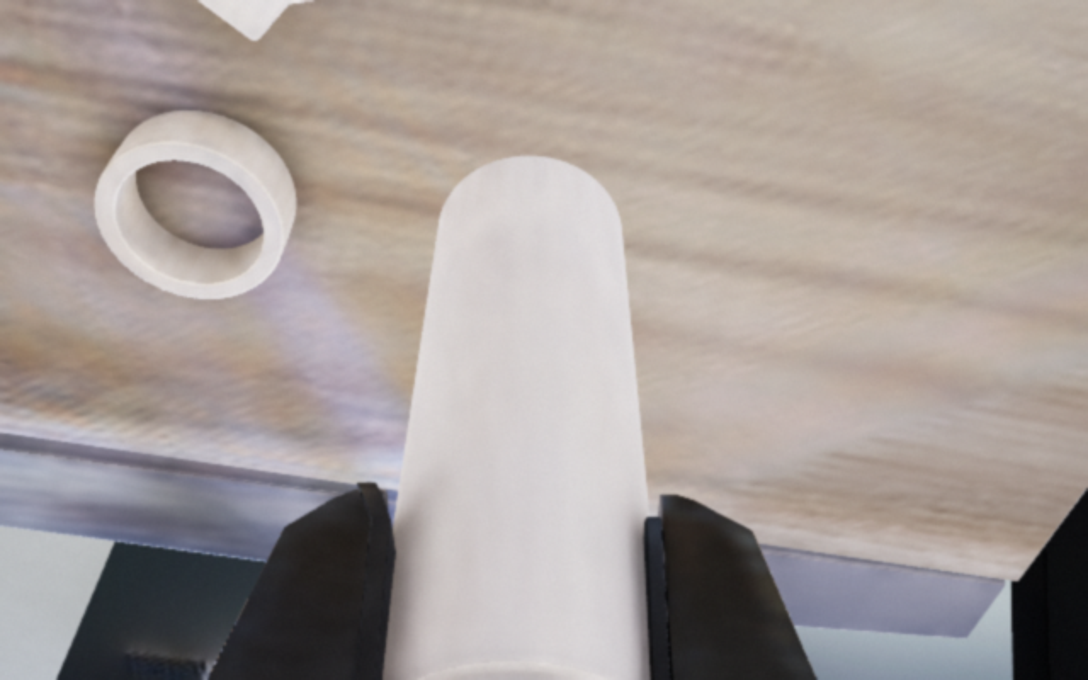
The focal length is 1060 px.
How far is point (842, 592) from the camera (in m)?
0.34
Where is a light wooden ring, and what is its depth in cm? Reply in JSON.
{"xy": [189, 266], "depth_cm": 25.6}
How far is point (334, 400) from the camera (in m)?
0.29
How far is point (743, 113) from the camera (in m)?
0.24
